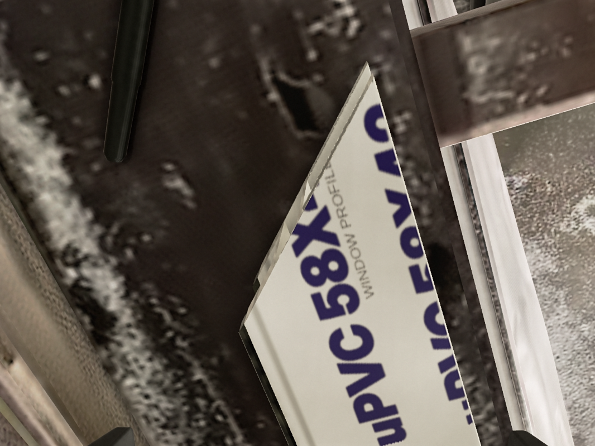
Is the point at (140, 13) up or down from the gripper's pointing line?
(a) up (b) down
a
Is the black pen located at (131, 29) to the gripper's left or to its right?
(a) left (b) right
a
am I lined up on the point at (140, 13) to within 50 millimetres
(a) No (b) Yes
a
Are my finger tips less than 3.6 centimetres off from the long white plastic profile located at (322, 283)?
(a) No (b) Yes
a
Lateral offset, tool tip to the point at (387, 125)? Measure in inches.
right: 0.6 inches
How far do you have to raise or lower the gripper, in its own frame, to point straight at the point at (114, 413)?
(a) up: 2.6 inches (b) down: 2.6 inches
b
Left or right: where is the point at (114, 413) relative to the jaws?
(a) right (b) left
b
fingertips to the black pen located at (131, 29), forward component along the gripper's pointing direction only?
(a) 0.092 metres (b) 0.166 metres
a
